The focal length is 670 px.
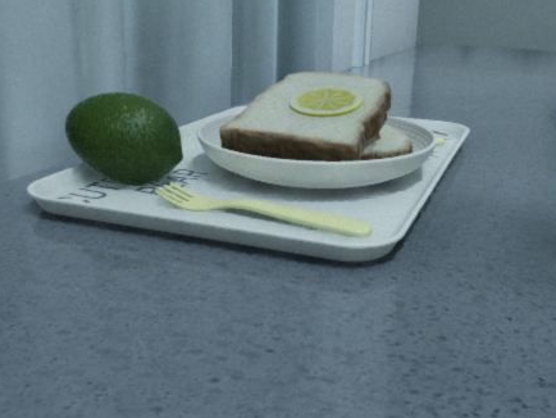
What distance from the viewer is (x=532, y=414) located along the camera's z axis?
0.247 metres

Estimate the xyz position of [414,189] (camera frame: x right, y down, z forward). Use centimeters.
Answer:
(10.5, -1.5, 50.9)

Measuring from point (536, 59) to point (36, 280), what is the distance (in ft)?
4.275

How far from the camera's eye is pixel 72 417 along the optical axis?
0.249 meters

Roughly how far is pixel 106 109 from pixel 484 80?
0.786 m

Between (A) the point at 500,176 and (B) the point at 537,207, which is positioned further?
(A) the point at 500,176

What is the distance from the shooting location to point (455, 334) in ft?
1.004

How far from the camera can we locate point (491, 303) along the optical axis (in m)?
0.336

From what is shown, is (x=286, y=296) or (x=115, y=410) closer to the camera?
(x=115, y=410)

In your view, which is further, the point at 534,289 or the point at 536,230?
the point at 536,230

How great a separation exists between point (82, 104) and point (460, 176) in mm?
305

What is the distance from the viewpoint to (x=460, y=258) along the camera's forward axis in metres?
0.391

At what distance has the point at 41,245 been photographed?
406 mm

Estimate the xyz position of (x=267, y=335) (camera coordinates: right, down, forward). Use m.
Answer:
(-0.005, 0.058, 0.305)

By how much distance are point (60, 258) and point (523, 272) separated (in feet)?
0.867

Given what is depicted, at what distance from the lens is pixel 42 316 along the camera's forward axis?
0.323m

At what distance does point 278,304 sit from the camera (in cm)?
33.4
